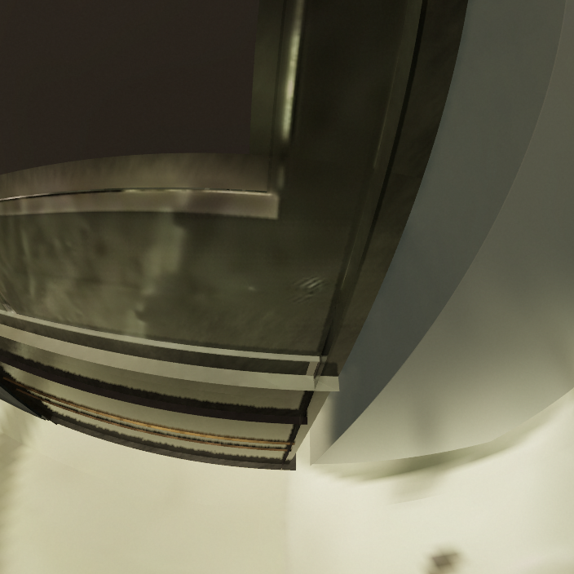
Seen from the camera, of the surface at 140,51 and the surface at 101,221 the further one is the surface at 101,221.
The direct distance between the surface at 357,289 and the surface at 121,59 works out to 305 millimetres.
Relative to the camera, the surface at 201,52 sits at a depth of 141 millimetres.
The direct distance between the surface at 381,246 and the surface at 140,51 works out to 262 millimetres.
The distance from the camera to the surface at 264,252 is 265 millimetres.
